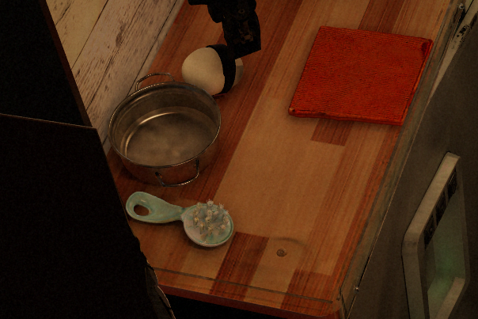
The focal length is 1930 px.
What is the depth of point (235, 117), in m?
1.64
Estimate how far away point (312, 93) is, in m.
1.63
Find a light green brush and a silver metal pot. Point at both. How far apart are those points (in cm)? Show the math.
Light green brush: pixel (208, 228), depth ≈ 152.7 cm
Silver metal pot: pixel (165, 129), depth ≈ 163.6 cm
Offset in the image plane ≈ 8.5 cm
Depth offset = 163.6 - 152.7 = 10.9 cm
Total distance = √(offset in the image plane² + depth offset²) = √(8.5² + 10.9²) = 13.8 cm
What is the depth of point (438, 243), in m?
1.79
